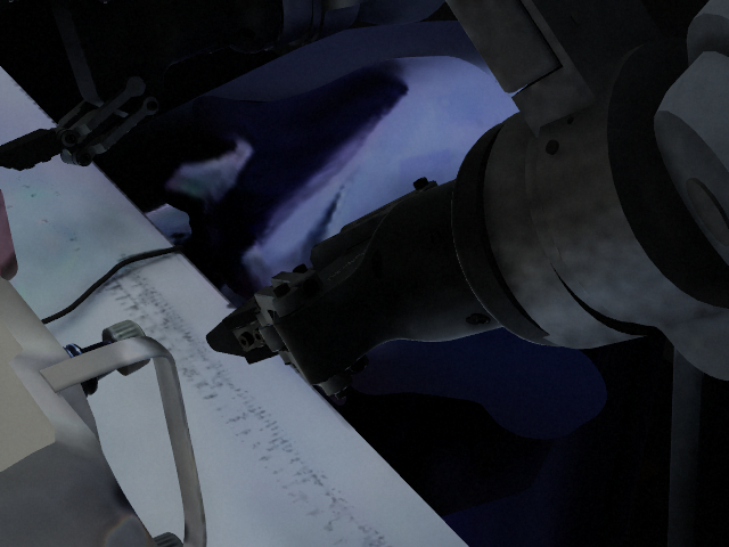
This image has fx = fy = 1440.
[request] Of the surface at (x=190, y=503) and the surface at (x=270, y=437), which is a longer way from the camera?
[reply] the surface at (x=270, y=437)
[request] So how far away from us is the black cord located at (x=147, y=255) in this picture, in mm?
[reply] approx. 813mm
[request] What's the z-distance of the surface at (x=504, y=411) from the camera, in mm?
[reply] approx. 760mm
